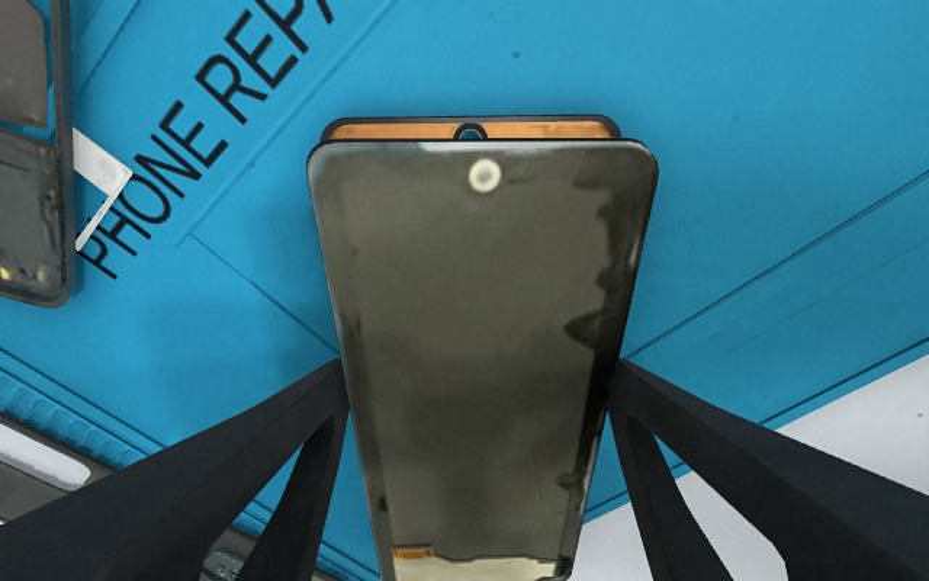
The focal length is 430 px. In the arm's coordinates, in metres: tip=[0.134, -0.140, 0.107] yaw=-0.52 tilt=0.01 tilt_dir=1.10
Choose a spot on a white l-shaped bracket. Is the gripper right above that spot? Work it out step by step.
White l-shaped bracket: pixel (111, 182)
Going straight down, the gripper lands at: (476, 340)
Error right in the picture ≈ -0.093 m
Error up in the picture ≈ 0.048 m
Picture right, in the arm's axes = (cos(yaw), sin(yaw)) = (cos(-0.52), sin(-0.52)) = (0.868, -0.497)
Picture up, in the arm's axes = (-sin(yaw), cos(yaw)) = (0.497, 0.868)
Move = error right · picture right + error up · picture up = -0.093 · (0.868, -0.497) + 0.048 · (0.497, 0.868) = (-0.057, 0.088) m
Goal = tip + move = (0.134, -0.140) + (-0.057, 0.088) = (0.077, -0.052) m
Distance to move = √((-0.057)² + 0.088²) = 0.105 m
Lined up (within 0.02 m)? 0.105 ≥ 0.02, so no
